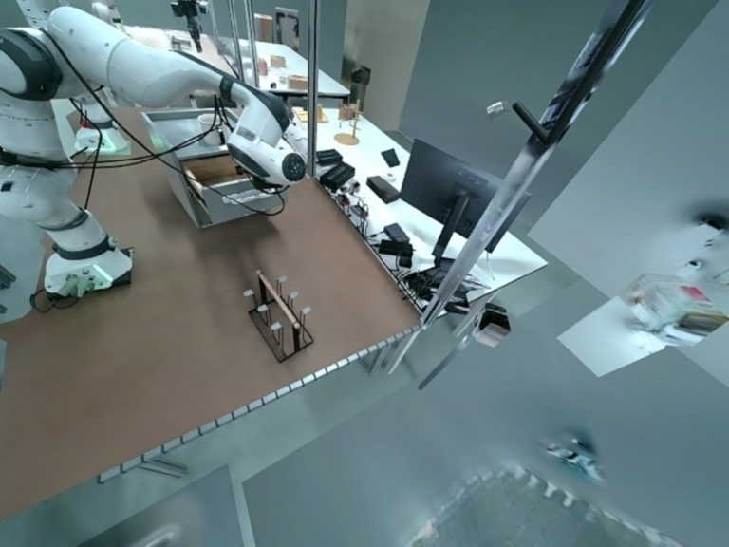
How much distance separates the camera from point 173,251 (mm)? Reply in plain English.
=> Point 173,251 is at a depth of 1052 millimetres.
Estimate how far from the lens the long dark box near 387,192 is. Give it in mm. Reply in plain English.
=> In this image, the depth of the long dark box near 387,192 is roughly 1592 millimetres.
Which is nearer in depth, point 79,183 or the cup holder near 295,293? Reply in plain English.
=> Measured from the camera, the closer of point 79,183 and the cup holder near 295,293 is the cup holder near 295,293.
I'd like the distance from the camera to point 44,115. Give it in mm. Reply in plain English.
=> The camera sees point 44,115 at a depth of 572 millimetres.
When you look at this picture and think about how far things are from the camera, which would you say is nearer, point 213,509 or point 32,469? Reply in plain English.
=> Of point 213,509 and point 32,469, the one in front from the camera's view is point 32,469.
